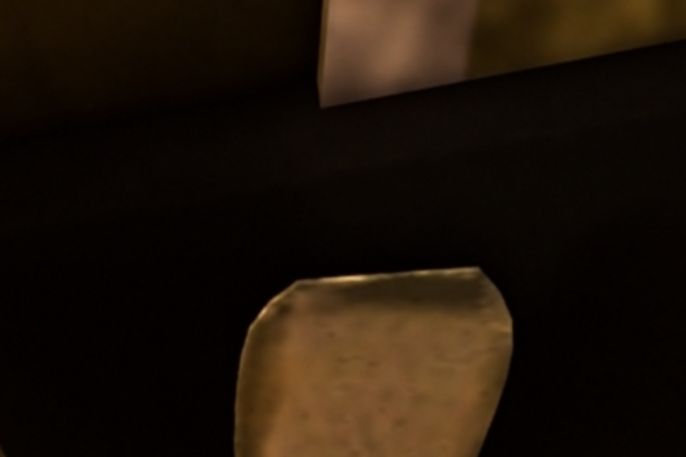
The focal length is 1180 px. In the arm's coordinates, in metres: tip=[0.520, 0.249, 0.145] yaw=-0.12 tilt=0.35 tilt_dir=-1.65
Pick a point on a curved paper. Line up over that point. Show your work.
Curved paper: at (332, 371)
Going straight down, the gripper lands at: (290, 68)
Gap right in the image ≈ 0.008 m
Gap up in the image ≈ -0.048 m
Image right, in the arm's axes = (cos(yaw), sin(yaw)) = (cos(-0.12), sin(-0.12)) = (0.993, -0.120)
Image up, in the arm's axes = (-sin(yaw), cos(yaw)) = (0.120, 0.993)
Move = gap right × image right + gap up × image up = 0.008 × (0.993, -0.120) + (-0.048) × (0.120, 0.993) = (0.002, -0.049) m
Goal = tip + move = (0.520, 0.249) + (0.002, -0.049) = (0.522, 0.200) m
Length of the move = √(0.002² + (-0.049)²) = 0.049 m
Lined up already (within 0.02 m)? 0.049 ≥ 0.02, so no
